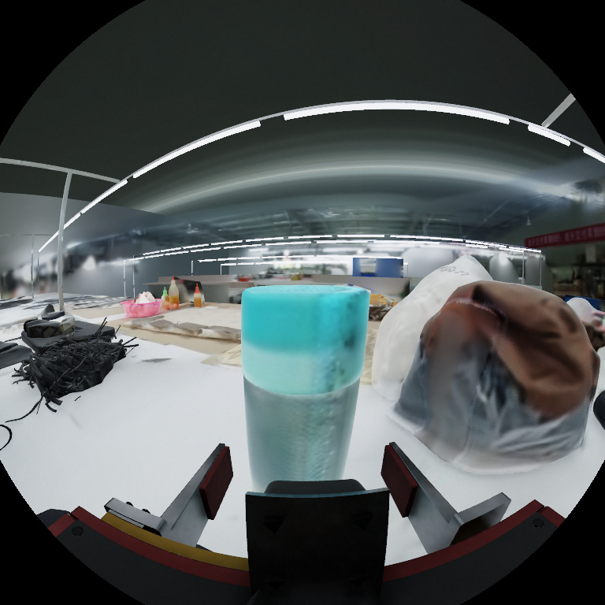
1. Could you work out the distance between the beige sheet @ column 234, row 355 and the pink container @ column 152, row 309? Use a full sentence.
Going straight from the beige sheet @ column 234, row 355 to the pink container @ column 152, row 309 covers 33.6 inches.
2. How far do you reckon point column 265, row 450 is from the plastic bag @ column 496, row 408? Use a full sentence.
As the crow flies, point column 265, row 450 to the plastic bag @ column 496, row 408 is 8.4 inches.
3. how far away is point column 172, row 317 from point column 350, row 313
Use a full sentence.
The estimated distance from point column 172, row 317 to point column 350, row 313 is 46.4 inches.
